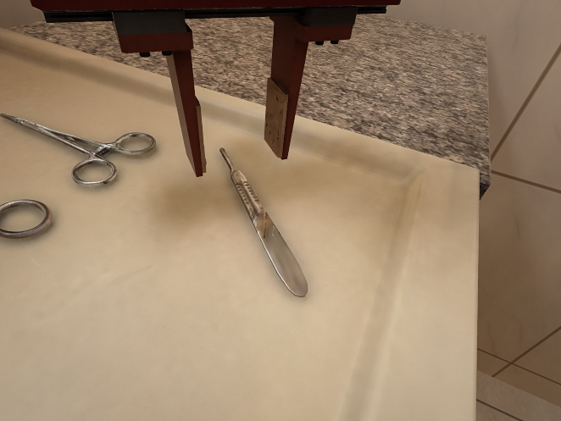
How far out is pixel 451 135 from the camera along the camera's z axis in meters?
0.275

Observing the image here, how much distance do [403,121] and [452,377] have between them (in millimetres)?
218

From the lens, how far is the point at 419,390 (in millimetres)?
119

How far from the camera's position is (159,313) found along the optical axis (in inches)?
5.78

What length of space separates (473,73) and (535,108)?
266 millimetres

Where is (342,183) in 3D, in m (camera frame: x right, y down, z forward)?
(0.043, -0.019, 0.227)

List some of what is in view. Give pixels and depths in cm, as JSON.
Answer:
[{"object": "silver ring handled forceps", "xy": [103, 149], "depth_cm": 22.5}, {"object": "silver scalpel handle", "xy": [275, 242], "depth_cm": 17.9}]

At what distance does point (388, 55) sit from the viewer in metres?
0.413

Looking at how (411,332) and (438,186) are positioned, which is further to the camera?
(438,186)

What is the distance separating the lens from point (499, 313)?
2.832 ft

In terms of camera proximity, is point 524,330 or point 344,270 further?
point 524,330

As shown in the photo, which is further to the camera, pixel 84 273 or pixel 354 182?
pixel 354 182

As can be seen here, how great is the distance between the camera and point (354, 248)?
185mm

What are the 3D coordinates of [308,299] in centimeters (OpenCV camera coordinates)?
(1.4, 4.3, 15.9)

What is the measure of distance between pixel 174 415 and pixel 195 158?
0.365 feet

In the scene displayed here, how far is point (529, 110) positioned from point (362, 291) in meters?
0.597

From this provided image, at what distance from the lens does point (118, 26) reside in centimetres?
11.1

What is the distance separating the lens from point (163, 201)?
7.86 inches
